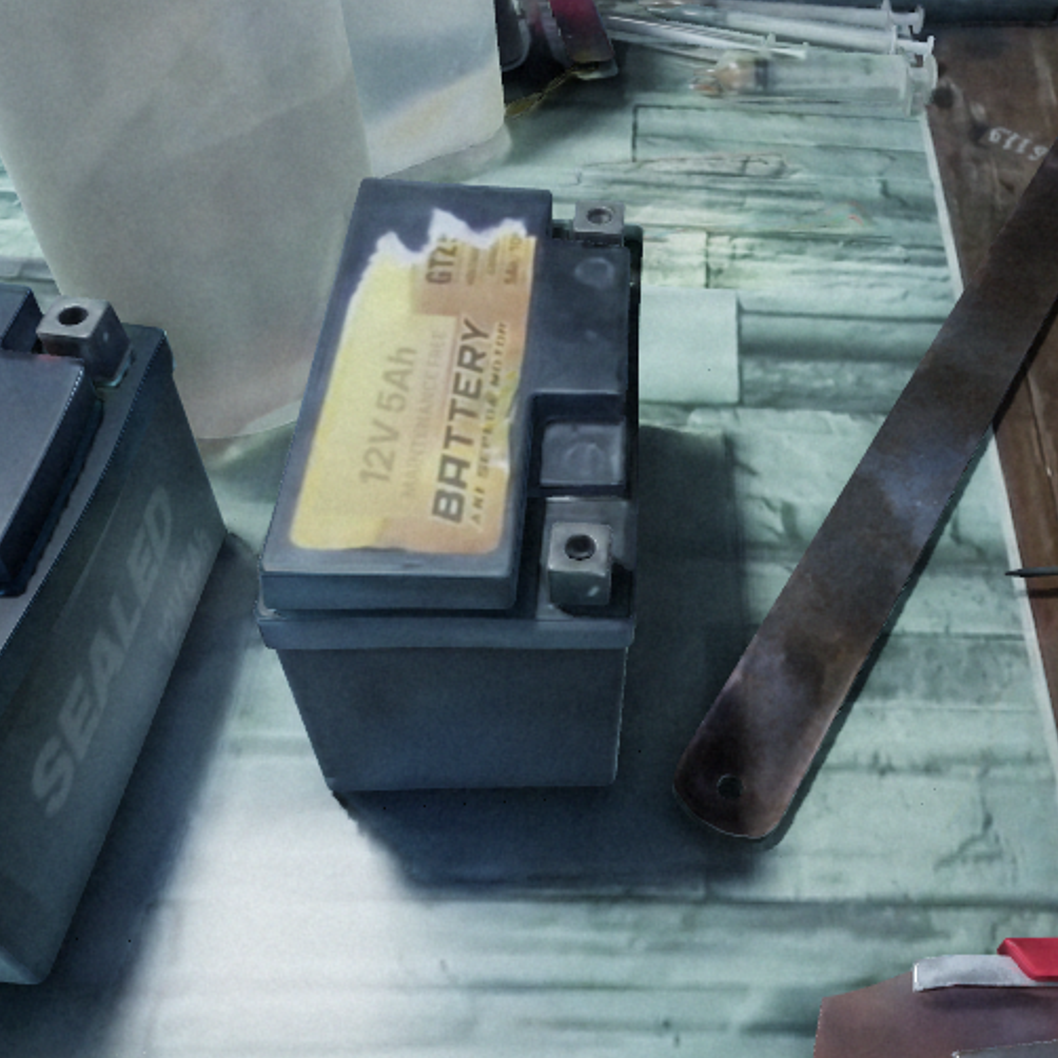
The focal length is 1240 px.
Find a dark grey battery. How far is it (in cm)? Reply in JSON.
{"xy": [477, 361], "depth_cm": 25.7}
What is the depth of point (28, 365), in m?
0.249
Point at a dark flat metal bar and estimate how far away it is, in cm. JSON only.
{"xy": [919, 458], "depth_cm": 35.9}
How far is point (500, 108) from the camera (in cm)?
43.7
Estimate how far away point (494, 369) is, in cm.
25.6
